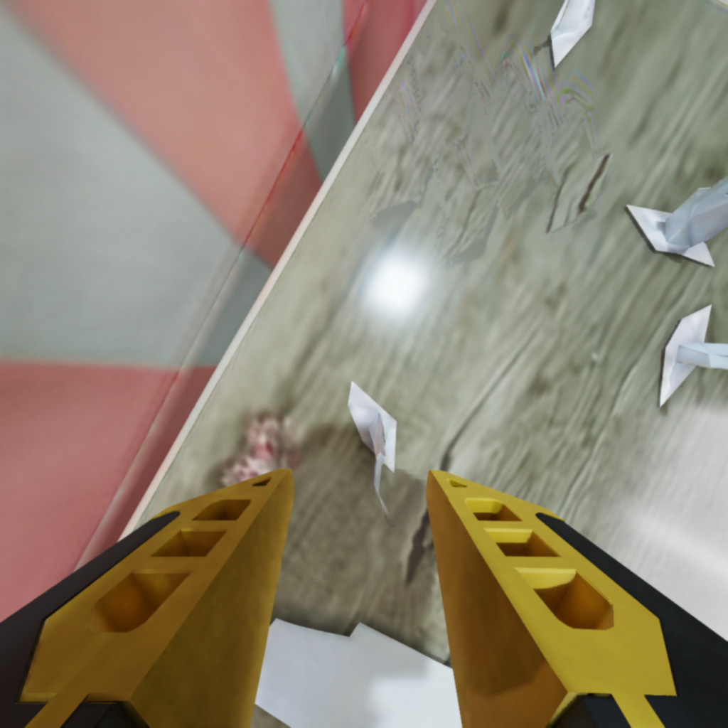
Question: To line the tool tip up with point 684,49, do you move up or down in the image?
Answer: Up

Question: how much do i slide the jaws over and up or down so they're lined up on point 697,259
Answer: 196 millimetres to the right, 82 millimetres up

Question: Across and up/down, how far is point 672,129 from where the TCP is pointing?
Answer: 183 millimetres to the right, 153 millimetres up

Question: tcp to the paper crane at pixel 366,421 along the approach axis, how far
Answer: About 49 millimetres

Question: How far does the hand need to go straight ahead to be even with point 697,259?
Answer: About 81 millimetres

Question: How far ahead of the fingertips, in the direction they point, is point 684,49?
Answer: About 127 millimetres

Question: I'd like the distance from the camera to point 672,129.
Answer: About 137 millimetres

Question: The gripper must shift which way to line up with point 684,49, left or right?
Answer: Right

